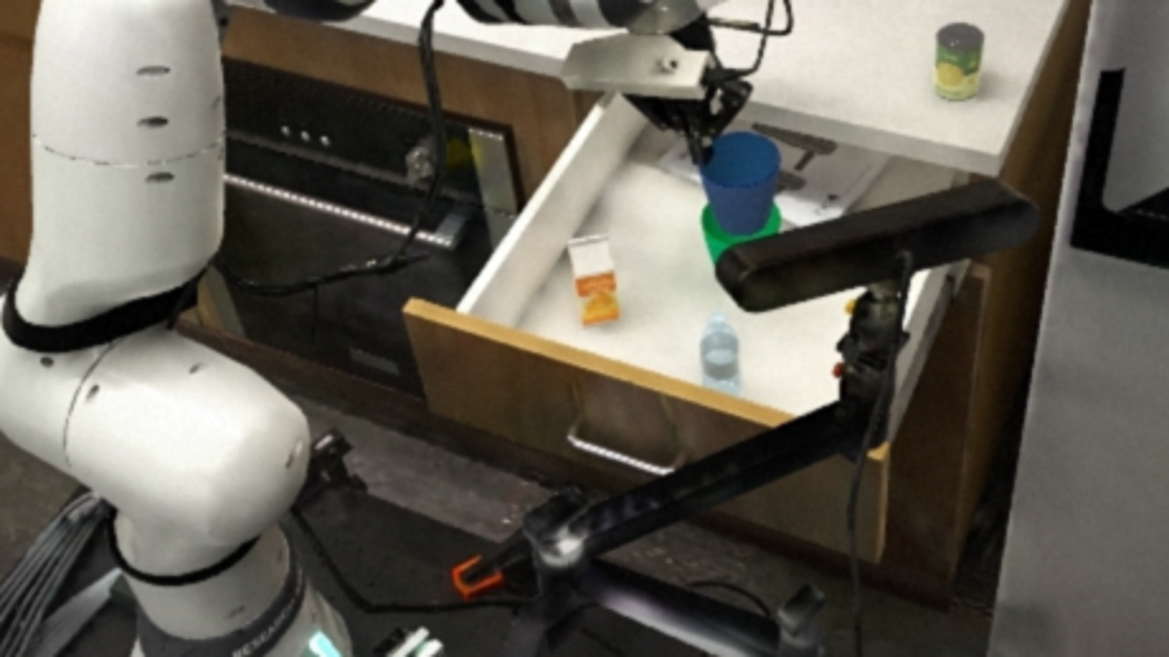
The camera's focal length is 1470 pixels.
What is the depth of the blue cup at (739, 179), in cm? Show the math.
Physical size: about 10.1 cm
Edge pixels: (739, 131), (739, 235)
Apparent size = 235 - 131 = 104 px
Depth = focal length * physical size / apparent size = 1470 * 10.1 / 104 = 142.8 cm
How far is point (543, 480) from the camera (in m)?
2.217
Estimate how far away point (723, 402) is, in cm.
123.3
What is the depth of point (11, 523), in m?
2.297
